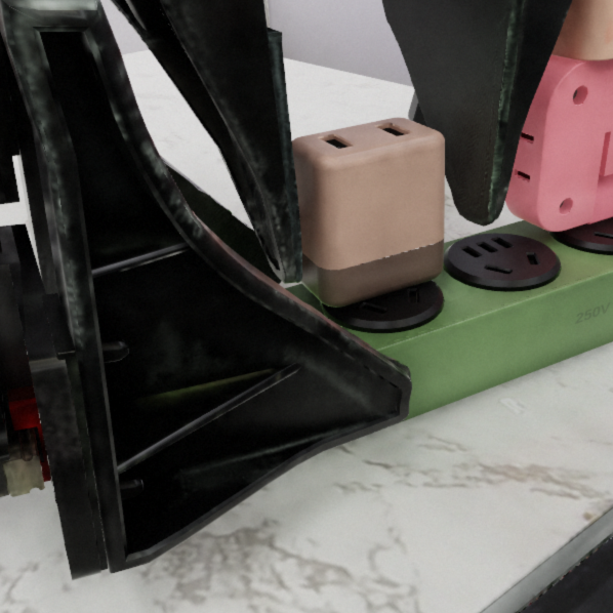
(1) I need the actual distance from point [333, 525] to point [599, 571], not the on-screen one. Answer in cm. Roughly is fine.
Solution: 6cm
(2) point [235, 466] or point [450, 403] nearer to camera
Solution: point [235, 466]
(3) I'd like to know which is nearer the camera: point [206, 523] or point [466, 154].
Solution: point [206, 523]
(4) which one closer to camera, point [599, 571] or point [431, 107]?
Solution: point [599, 571]
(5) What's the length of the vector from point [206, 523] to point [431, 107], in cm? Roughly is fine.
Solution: 14cm
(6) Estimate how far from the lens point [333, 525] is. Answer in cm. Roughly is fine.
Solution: 17cm
